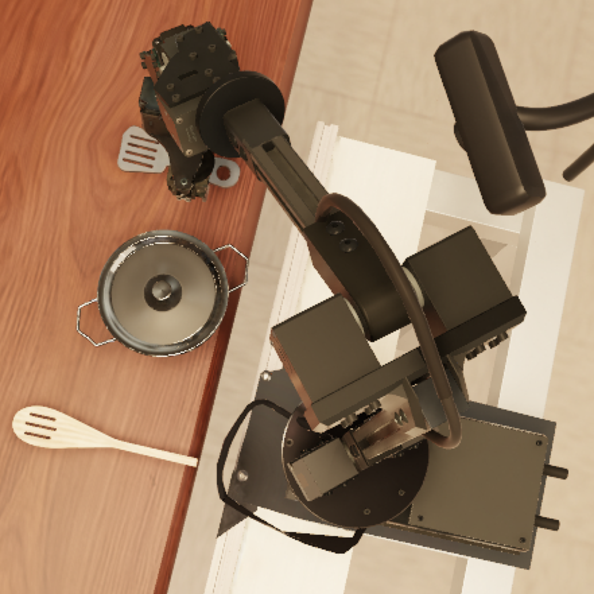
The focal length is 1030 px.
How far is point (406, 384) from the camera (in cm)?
44.1
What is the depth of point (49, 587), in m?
0.78
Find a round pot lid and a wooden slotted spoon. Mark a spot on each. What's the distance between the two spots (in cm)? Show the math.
Round pot lid: pixel (156, 282), depth ≈ 77.0 cm
Wooden slotted spoon: pixel (62, 438), depth ≈ 79.1 cm
Gap in the image plane ≈ 14.1 cm
Depth gap = 79.1 - 77.0 = 2.1 cm
Straight-line distance = sqrt(gap in the image plane^2 + depth gap^2) = sqrt(14.1^2 + 2.1^2) = 14.3 cm
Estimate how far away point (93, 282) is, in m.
0.82
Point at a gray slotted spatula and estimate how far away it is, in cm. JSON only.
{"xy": [132, 167], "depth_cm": 83.4}
